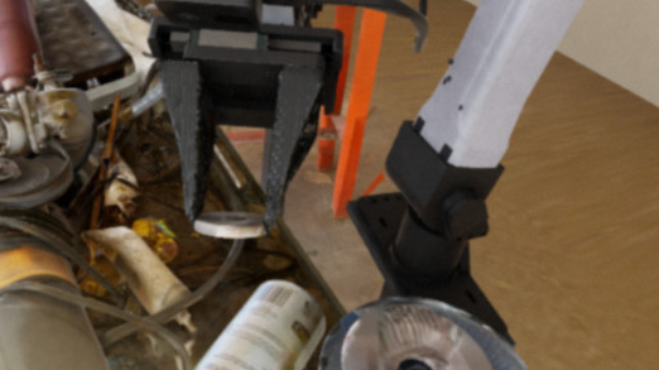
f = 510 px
Question: i need the depth for the grey carburetor located at <13, 137>
Answer: 45.3 cm

Question: In this picture, how far from the camera is point <297, 321>?
Answer: 38.6 cm

Question: distance point <139, 85> and the grey carburetor located at <13, 137>
Answer: 23.3 cm

Question: If I drew a straight line from point <306, 359> to point <115, 62>, how long would it be?
Answer: 42.7 cm

